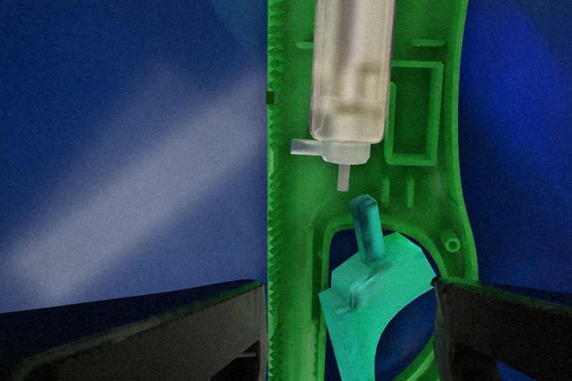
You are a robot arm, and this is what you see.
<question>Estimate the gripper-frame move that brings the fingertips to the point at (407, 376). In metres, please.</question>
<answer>The gripper should go 0.013 m right, 0.022 m down and 0.013 m forward.</answer>
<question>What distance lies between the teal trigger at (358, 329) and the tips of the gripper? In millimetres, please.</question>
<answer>9 mm from the fingertips.</answer>
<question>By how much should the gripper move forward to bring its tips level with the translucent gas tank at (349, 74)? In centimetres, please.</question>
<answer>Still 0.9 cm.</answer>
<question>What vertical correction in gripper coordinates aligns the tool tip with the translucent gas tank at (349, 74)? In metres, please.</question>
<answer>Shift 0.042 m up.</answer>
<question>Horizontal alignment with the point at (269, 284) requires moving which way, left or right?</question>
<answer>For the point at (269, 284), it's left.</answer>
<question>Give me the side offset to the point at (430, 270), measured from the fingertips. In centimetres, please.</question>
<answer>It comes to 1.7 cm right.</answer>
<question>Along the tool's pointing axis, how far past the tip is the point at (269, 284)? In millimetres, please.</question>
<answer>Looks like 13 mm.</answer>
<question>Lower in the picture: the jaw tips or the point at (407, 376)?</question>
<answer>The point at (407, 376) is lower in the picture.</answer>
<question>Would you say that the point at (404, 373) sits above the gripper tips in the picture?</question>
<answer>No.</answer>
